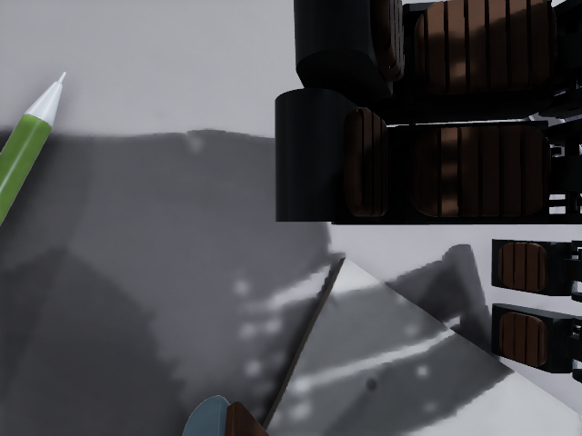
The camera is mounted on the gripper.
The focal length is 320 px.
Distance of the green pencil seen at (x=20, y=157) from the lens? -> ~3.5 inches.
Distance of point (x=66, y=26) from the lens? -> ~4.3 inches.
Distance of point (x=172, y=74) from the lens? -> ~4.7 inches.
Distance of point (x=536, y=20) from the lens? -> ~2.4 inches.
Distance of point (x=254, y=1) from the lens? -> ~5.5 inches.
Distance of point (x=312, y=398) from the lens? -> ~4.0 inches.
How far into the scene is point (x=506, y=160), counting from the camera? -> ~2.4 inches.
